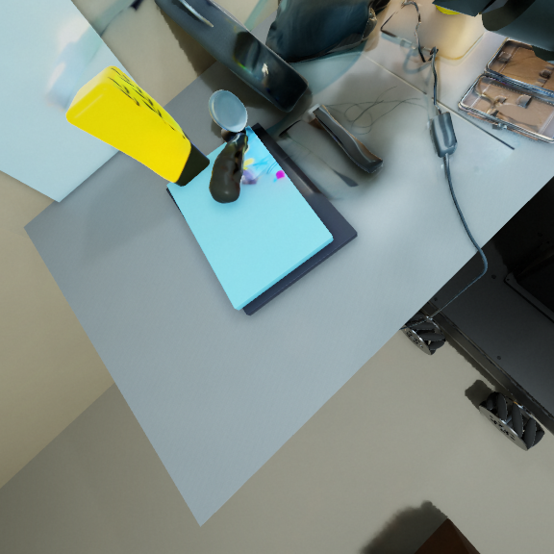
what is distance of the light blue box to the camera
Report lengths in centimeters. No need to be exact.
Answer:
The distance from the camera to the light blue box is 49cm.
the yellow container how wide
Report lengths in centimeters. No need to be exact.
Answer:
The span of the yellow container from edge to edge is 10cm.
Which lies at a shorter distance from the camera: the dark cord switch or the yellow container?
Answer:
Between the dark cord switch and the yellow container, the one closer to the camera is the yellow container.
